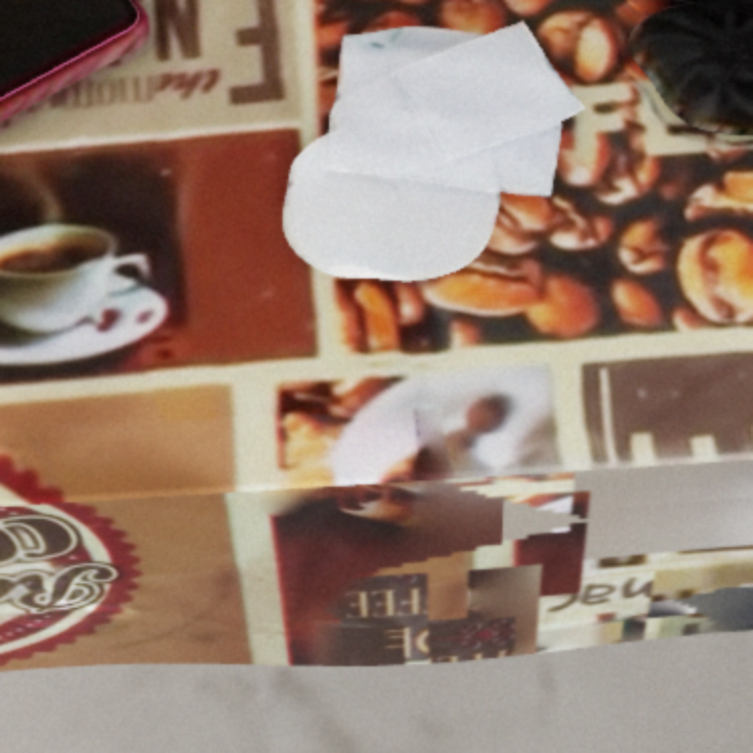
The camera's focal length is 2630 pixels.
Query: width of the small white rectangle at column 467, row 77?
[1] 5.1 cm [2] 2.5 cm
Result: 1
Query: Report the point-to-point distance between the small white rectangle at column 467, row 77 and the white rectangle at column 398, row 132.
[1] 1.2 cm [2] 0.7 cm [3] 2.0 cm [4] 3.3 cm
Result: 4
